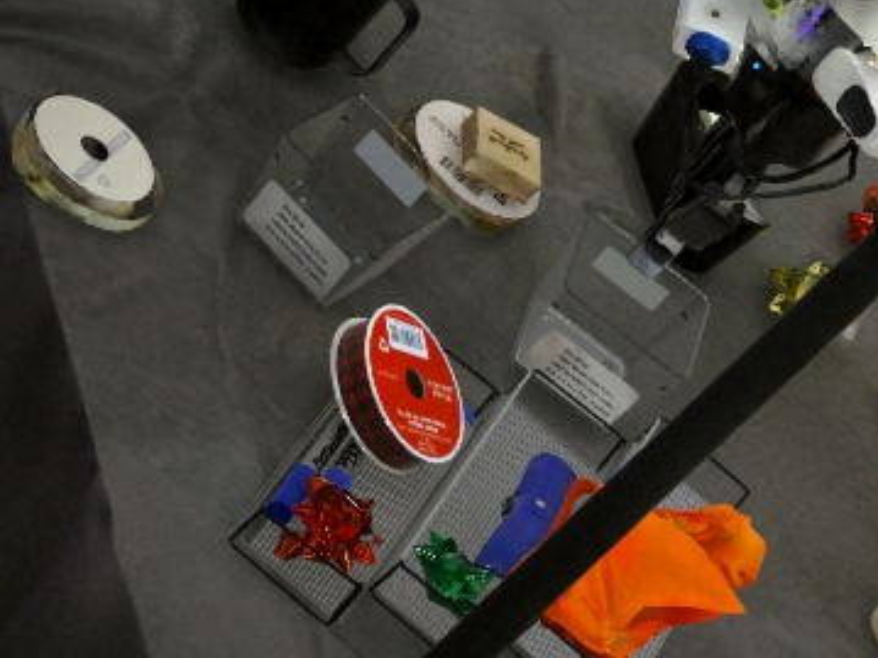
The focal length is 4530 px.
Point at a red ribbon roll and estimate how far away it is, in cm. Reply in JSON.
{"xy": [394, 346], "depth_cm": 268.5}
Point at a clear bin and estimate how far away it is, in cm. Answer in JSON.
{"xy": [602, 348], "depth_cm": 282.1}
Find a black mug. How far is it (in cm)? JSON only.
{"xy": [299, 6], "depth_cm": 289.8}
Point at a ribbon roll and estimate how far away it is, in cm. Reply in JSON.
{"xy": [55, 165], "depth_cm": 266.8}
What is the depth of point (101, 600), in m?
2.494
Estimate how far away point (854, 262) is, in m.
2.168
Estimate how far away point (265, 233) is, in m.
2.769
